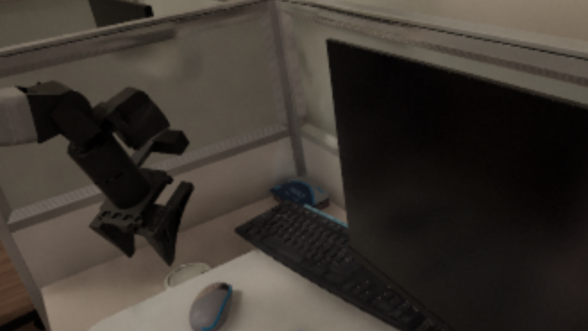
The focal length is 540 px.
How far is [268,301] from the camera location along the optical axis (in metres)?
0.862

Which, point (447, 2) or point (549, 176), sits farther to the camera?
point (447, 2)

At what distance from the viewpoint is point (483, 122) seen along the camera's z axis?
460 mm

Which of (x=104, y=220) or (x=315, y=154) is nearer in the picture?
(x=104, y=220)

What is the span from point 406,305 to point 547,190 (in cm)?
39.3

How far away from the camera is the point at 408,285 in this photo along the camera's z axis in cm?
67.3

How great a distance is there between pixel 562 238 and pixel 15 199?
96.5 cm

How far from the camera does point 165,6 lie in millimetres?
1963

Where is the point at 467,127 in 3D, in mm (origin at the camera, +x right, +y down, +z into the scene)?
(159, -34, 481)

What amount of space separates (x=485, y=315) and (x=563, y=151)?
0.228 m

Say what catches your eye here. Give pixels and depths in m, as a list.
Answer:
- mouse [202, 314]: 0.814 m

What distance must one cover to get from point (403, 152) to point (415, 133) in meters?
0.039

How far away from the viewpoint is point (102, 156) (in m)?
0.701

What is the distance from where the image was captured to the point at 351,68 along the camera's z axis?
2.088 ft

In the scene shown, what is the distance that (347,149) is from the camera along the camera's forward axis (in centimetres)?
70.8

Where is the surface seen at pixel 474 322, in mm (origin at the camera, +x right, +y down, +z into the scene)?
(197, 172, 565)

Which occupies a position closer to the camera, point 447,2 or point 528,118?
point 528,118

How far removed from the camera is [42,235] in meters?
1.078
